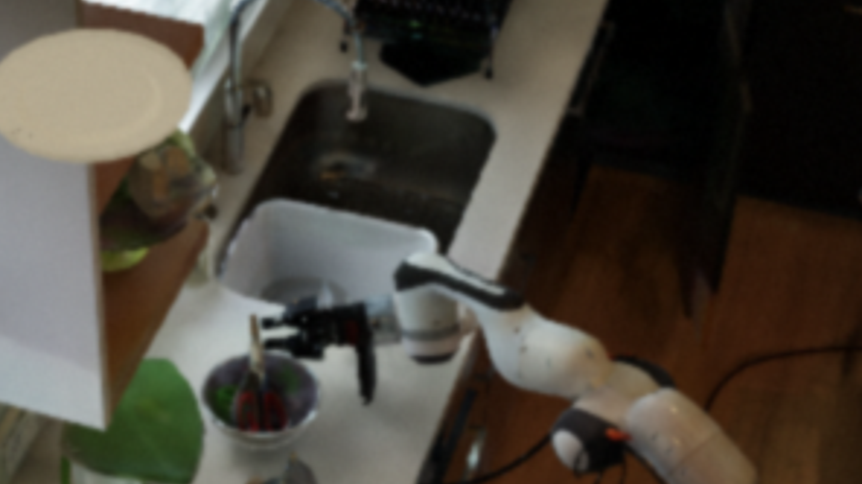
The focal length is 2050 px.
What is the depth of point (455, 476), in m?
3.541
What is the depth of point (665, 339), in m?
4.896
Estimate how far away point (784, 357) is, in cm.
485.2
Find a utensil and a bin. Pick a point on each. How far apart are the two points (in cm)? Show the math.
Utensil: at (240, 397), depth: about 338.3 cm
Bin: at (164, 427), depth: about 312.9 cm
Offset in the image plane: about 12.0 cm
Depth offset = 338.3 - 312.9 = 25.4 cm
Distance = sqrt(offset in the image plane^2 + depth offset^2) = sqrt(12.0^2 + 25.4^2) = 28.1 cm
